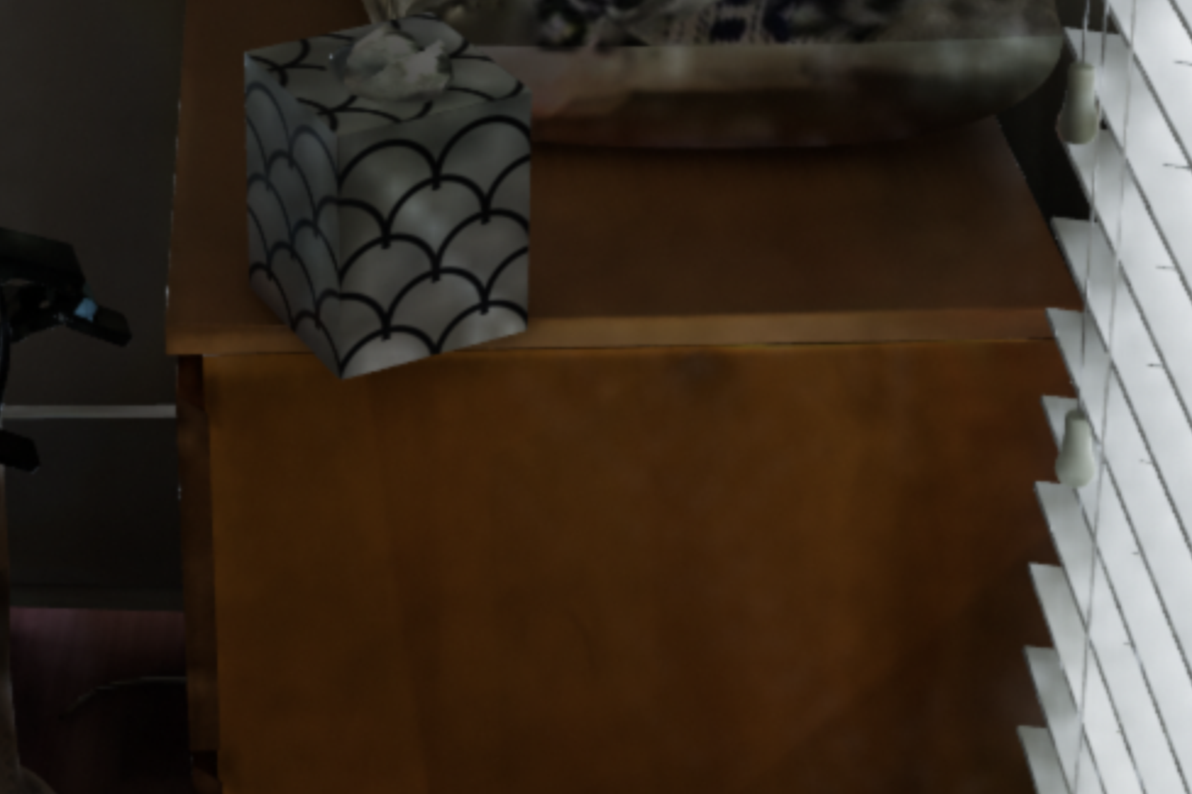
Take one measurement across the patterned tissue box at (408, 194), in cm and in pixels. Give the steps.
Actual span ≈ 15.1 cm
Endpoints: (246, 198), (529, 192)
Span in pixels = sqrt((529 - 246)^2 + (198 - 192)^2) = 283 px
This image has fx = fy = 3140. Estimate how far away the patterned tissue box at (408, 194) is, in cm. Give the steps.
Depth = focal length * actual span / span in pixels = 3140 * 15.1 / 283 = 167.5 cm
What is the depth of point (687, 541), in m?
1.669
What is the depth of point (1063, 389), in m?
1.641
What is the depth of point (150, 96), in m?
2.600
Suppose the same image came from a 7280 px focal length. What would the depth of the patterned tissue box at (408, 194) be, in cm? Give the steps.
Depth = focal length * actual span / span in pixels = 7280 * 15.1 / 283 = 388.4 cm
